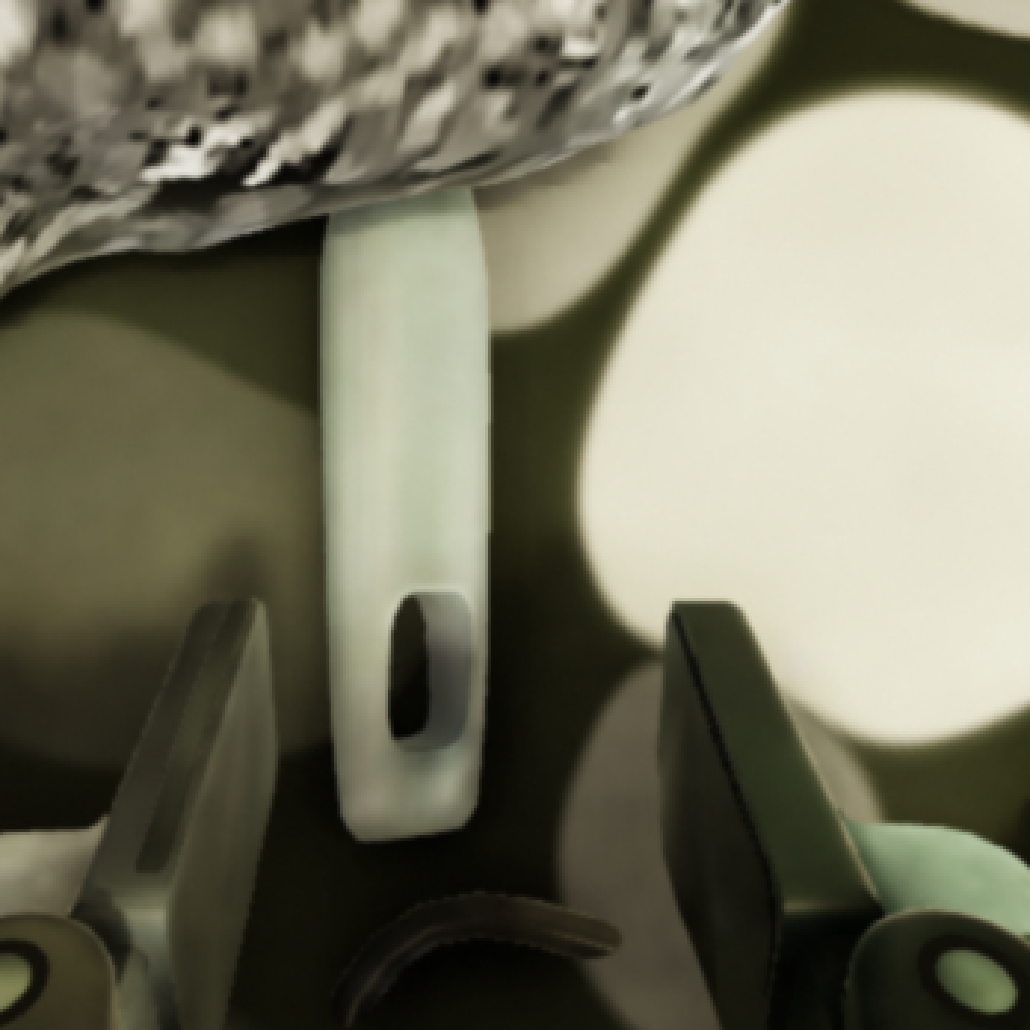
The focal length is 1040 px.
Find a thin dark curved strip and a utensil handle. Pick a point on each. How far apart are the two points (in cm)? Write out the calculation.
Thin dark curved strip: at (510, 921), depth ≈ 12.9 cm
Utensil handle: at (401, 522), depth ≈ 13.5 cm
Offset in the image plane ≈ 5.1 cm
Depth offset = 13.5 - 12.9 = 0.6 cm
Distance = sqrt(offset in the image plane^2 + depth offset^2) = sqrt(5.1^2 + 0.6^2) = 5.1 cm
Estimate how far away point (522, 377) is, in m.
0.16
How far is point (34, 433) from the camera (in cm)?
14.2
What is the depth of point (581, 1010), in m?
0.13
